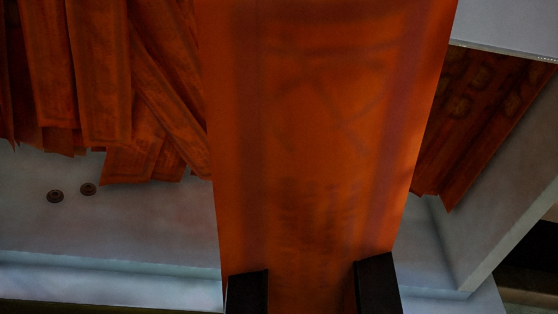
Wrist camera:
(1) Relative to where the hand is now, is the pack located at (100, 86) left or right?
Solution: left
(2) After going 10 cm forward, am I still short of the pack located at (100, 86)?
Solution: Yep
